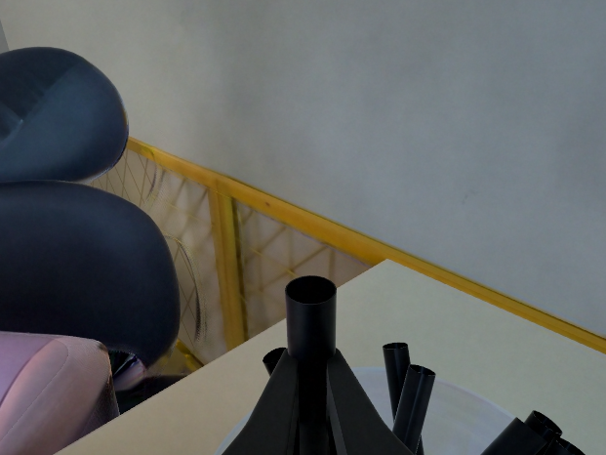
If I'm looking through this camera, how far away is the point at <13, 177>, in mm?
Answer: That's 593 mm.
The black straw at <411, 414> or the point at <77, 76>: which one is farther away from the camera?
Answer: That would be the point at <77, 76>.
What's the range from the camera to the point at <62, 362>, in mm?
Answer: About 412 mm from the camera.
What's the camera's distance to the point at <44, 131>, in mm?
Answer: Its depth is about 603 mm.
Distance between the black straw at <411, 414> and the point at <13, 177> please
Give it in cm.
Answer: I'd say 63.4 cm.
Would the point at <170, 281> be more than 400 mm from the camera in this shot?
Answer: Yep.
